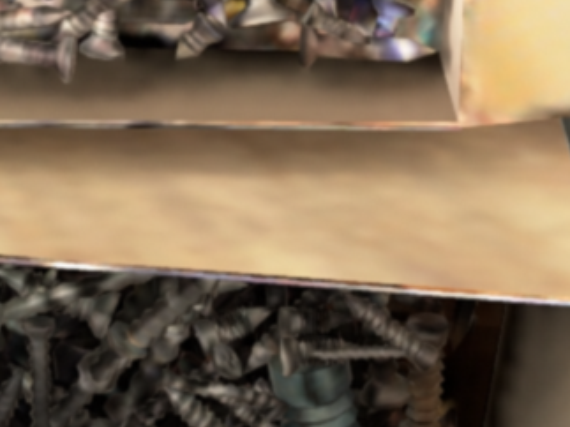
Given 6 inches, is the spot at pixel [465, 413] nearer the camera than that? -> No
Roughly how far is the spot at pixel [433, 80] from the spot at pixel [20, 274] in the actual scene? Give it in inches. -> Approx. 2 inches
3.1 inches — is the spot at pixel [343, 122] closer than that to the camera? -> No
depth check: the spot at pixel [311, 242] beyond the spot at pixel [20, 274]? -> No
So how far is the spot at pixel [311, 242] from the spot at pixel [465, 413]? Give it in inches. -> Approx. 2 inches
